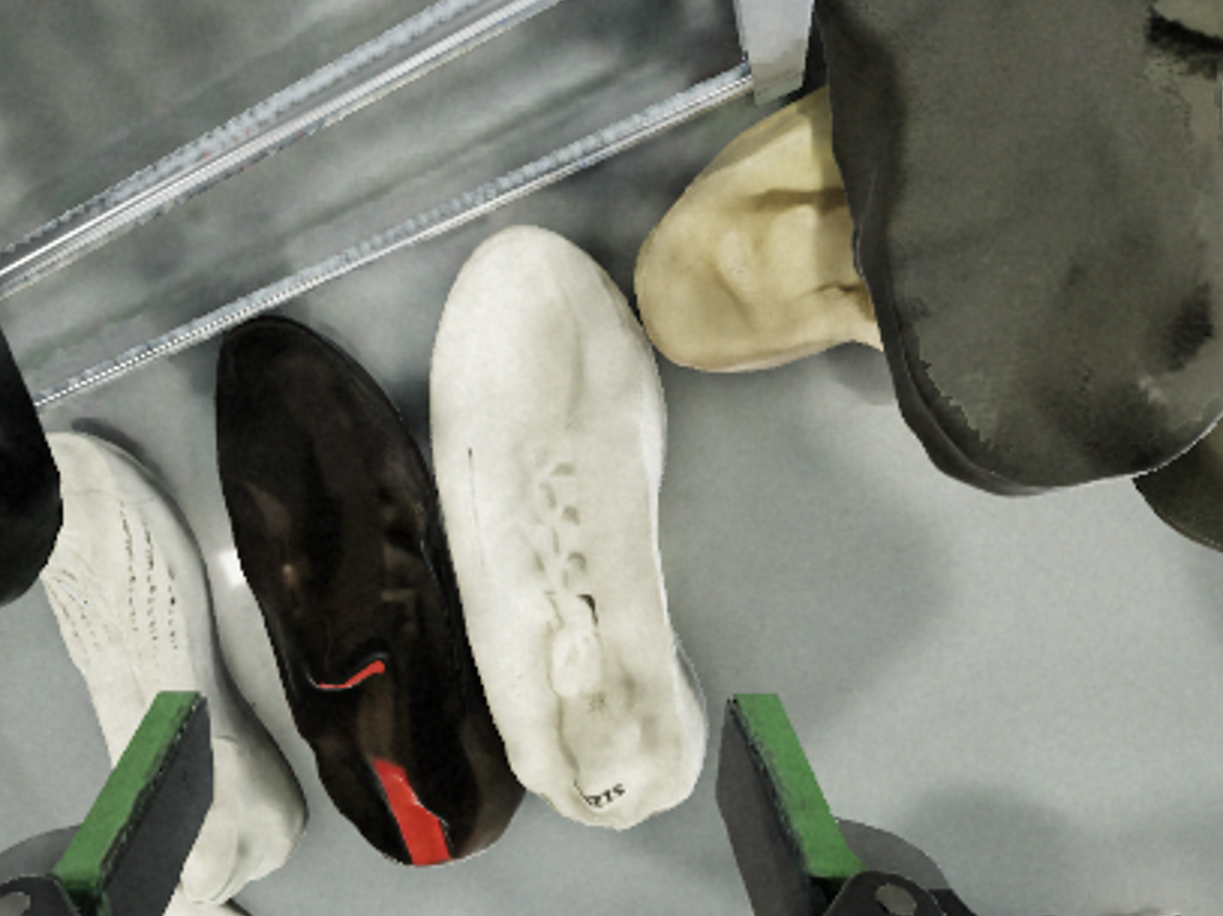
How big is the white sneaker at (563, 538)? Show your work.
Physical size ≈ 24.6 cm
Edges: (520, 225), (603, 825)
Size in pixels = √((603 − 520)² + (825 − 225)²) = 606 px
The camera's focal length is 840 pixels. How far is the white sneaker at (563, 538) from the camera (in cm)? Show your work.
Distance from the camera = focal length × physical size / size in pixels = 840 × 24.6 / 606 = 34.1 cm
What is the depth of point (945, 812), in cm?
36.1
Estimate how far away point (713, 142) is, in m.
0.326
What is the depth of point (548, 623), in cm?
36.7
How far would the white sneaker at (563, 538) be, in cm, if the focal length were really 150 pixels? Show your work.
Distance from the camera = focal length × physical size / size in pixels = 150 × 24.6 / 606 = 6.1 cm
